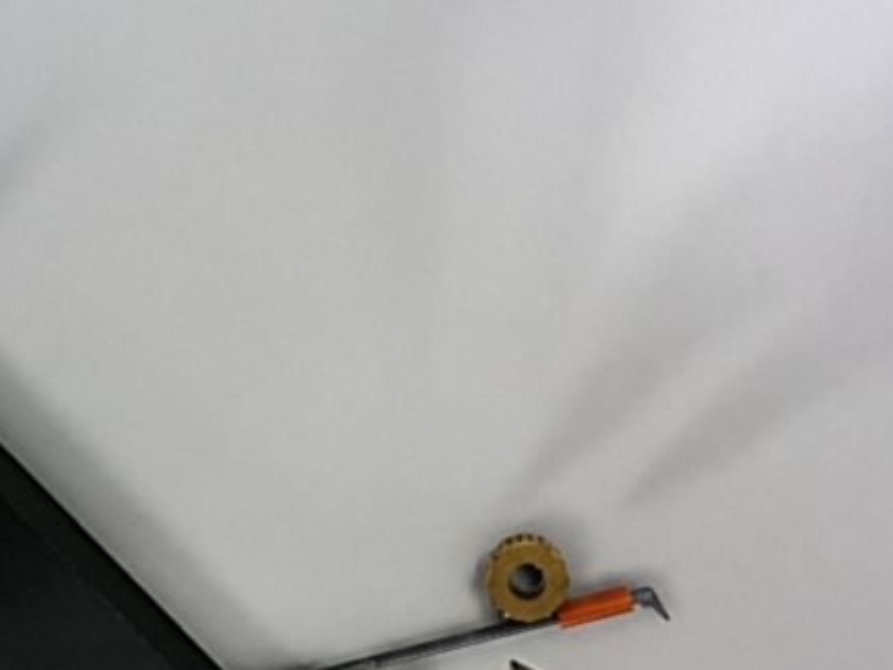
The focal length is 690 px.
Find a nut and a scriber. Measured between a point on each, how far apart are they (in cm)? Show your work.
Nut: at (520, 551), depth ~ 23.4 cm
Scriber: at (613, 600), depth ~ 23.7 cm
Difference in the image plane ~ 3.7 cm
Depth difference = 23.7 - 23.4 = 0.3 cm
Total distance = sqrt(difference in the image plane**2 + depth difference**2) = sqrt(3.7**2 + 0.3**2) = 3.7 cm
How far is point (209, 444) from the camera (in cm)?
24.8
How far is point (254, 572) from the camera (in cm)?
25.3
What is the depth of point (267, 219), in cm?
23.7
